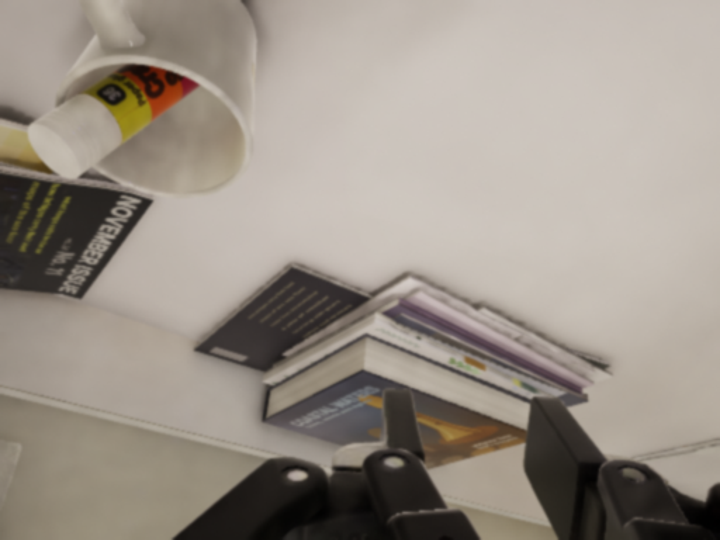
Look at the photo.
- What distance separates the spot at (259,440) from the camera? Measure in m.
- Roughly 0.686 m.
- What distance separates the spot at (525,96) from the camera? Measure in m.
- Roughly 0.390 m.
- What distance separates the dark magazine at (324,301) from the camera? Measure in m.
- Roughly 0.591 m.
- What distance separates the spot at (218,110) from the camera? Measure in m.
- Roughly 0.364 m.
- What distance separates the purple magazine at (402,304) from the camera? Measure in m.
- Roughly 0.554 m.
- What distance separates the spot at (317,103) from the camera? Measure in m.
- Roughly 0.400 m.
